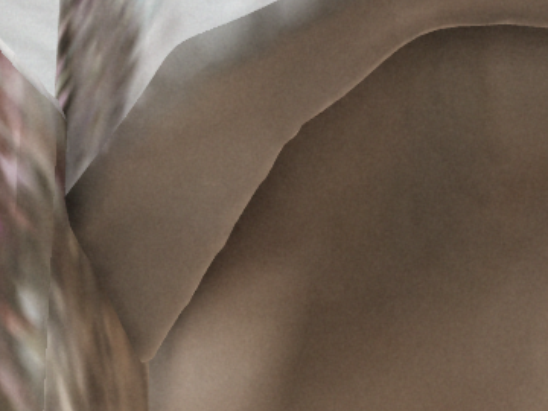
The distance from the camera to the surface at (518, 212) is 0.423 m.
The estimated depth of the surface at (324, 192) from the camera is 0.411 m.
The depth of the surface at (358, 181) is 0.414 m.
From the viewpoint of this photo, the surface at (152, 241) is 0.382 m away.
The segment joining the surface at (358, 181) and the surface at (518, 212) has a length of 0.021 m.
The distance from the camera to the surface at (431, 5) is 0.383 m.
